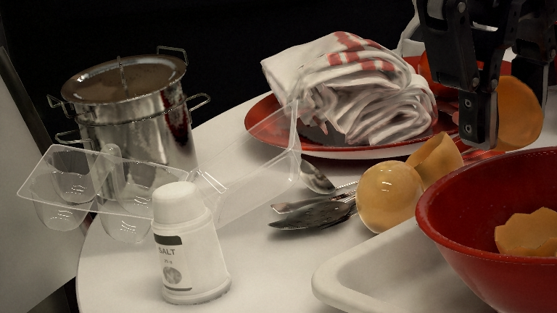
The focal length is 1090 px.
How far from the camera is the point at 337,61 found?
2.879 ft

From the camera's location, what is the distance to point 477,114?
1.997 feet

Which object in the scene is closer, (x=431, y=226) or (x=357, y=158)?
(x=431, y=226)

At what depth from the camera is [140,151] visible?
0.867 meters

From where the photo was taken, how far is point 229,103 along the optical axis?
1565 millimetres

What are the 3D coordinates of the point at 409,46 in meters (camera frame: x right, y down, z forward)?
(0.133, -0.113, 1.109)

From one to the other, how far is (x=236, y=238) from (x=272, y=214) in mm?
44

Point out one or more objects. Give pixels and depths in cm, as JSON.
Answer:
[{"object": "clear plastic egg carton", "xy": [223, 181], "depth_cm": 86.1}, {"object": "metal spoon", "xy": [315, 182], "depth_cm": 81.1}, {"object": "red striped white towel", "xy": [346, 77], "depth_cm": 87.8}, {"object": "white shaker", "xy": [178, 243], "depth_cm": 67.6}, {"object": "steel pot lid", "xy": [151, 69], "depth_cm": 89.9}]

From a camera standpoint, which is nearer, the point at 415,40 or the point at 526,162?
the point at 526,162

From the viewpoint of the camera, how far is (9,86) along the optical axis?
138.4 centimetres

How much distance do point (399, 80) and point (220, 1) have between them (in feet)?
2.223

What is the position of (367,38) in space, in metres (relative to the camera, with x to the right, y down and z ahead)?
(0.121, -0.161, 1.483)

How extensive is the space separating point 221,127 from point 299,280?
362 millimetres

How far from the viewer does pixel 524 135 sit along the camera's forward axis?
653 millimetres

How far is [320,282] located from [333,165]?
0.922 feet

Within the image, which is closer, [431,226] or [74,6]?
[431,226]

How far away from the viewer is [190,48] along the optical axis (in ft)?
5.090

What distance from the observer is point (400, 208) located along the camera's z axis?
28.41 inches
